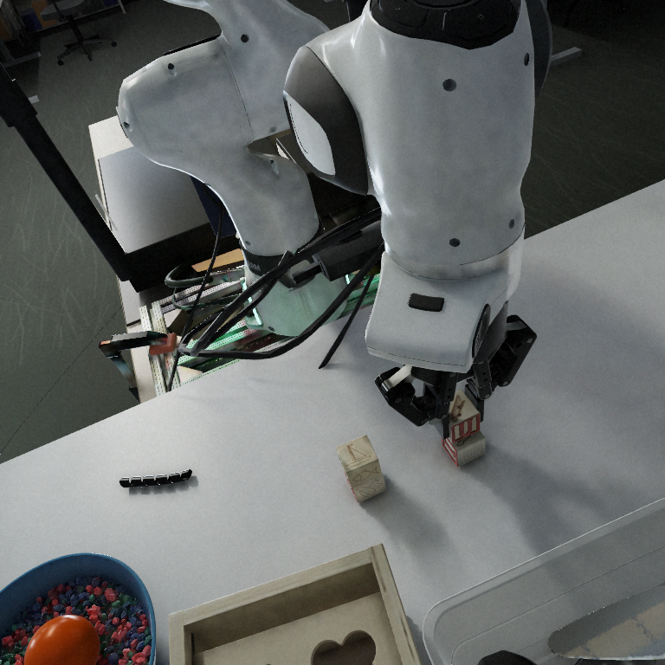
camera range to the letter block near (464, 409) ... 48.2cm
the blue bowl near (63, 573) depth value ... 46.3cm
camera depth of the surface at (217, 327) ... 33.1cm
